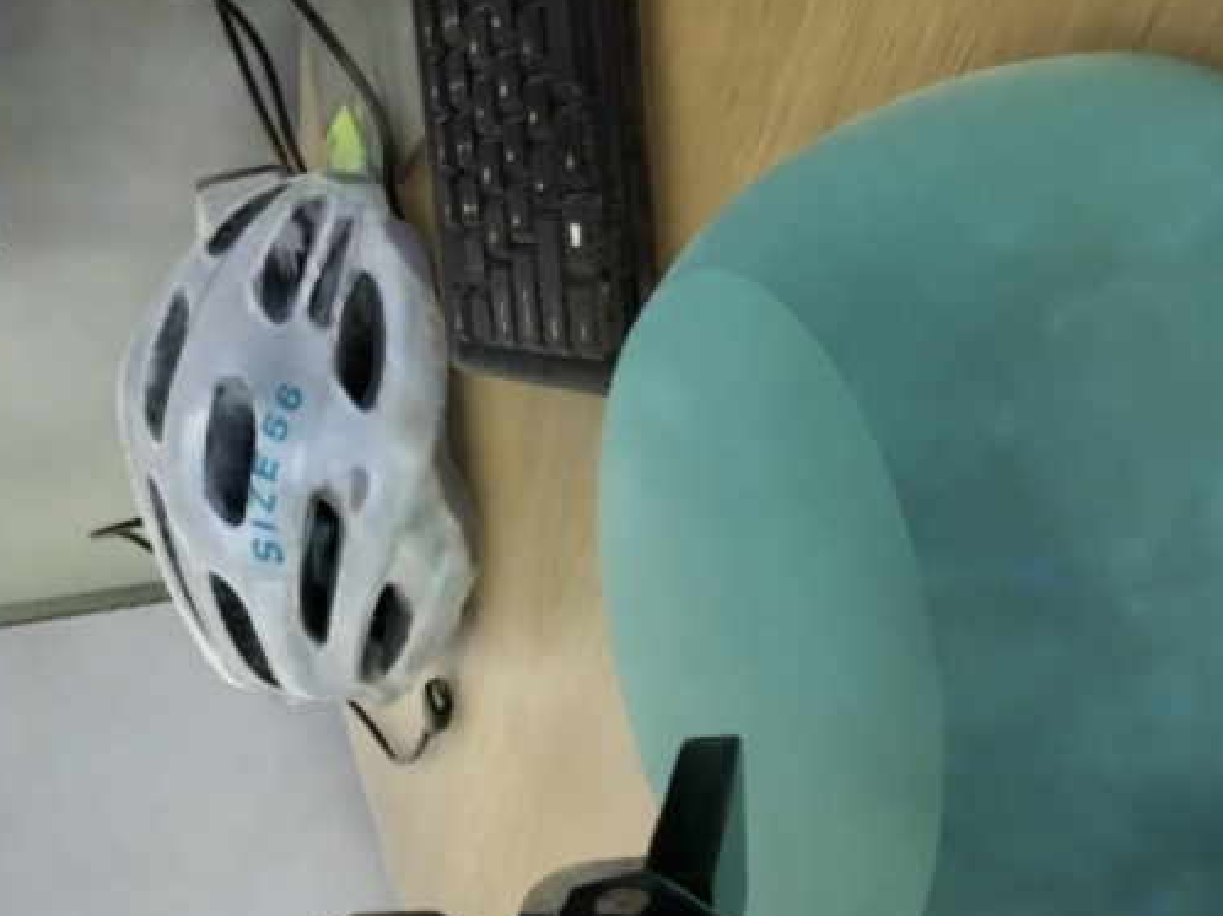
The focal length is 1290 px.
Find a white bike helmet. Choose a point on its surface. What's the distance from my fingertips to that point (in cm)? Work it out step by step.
Where the fingertips would meet: at (1074, 757), depth ≈ 17.0 cm
White bike helmet: at (278, 386), depth ≈ 52.3 cm
Ahead = object depth − fingertip depth = 52.3 − 17.0 = 35.3 cm
Right of the fingertips ≈ -24.7 cm
Down from the fingertips ≈ -9.5 cm
Total distance = √(ahead² + right² + down²) = √(35.3² + (-24.7)² + (-9.5)²) = 44.1 cm
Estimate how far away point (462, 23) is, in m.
0.400
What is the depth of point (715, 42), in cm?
31.4
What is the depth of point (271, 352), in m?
0.525
